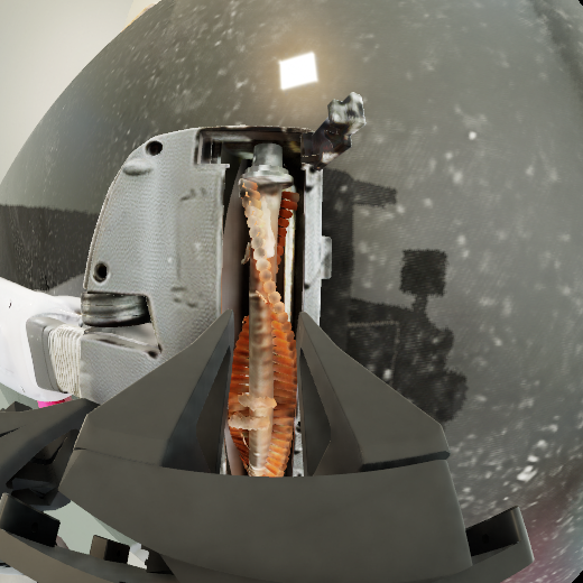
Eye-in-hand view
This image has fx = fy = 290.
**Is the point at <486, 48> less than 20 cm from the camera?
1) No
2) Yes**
2

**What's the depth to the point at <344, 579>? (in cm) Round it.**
3 cm

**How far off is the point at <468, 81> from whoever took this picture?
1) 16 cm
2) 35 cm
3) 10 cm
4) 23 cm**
3

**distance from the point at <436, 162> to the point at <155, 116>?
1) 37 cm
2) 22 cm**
2

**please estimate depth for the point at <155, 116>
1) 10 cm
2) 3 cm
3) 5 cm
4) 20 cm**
4

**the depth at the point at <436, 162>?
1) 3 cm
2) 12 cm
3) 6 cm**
2

